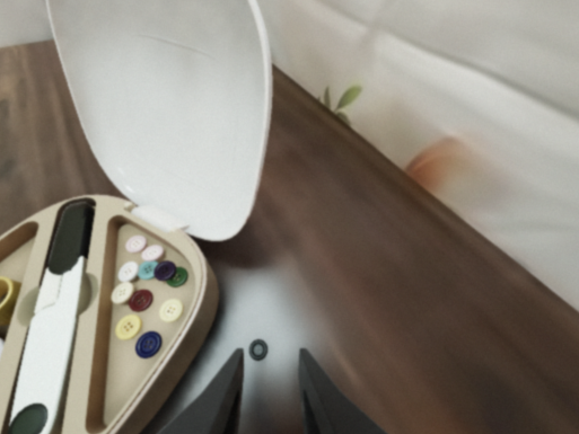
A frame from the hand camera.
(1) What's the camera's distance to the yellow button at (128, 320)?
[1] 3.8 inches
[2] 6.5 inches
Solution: 1
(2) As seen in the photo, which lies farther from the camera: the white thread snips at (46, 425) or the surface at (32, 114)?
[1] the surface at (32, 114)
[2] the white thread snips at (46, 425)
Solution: 1
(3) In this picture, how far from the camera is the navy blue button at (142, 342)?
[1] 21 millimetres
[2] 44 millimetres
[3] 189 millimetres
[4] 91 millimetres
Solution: 4
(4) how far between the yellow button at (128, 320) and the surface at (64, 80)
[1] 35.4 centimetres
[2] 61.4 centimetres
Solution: 1
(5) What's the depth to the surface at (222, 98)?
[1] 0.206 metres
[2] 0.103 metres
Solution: 2
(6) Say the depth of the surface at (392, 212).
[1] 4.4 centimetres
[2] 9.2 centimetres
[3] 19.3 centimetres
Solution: 3
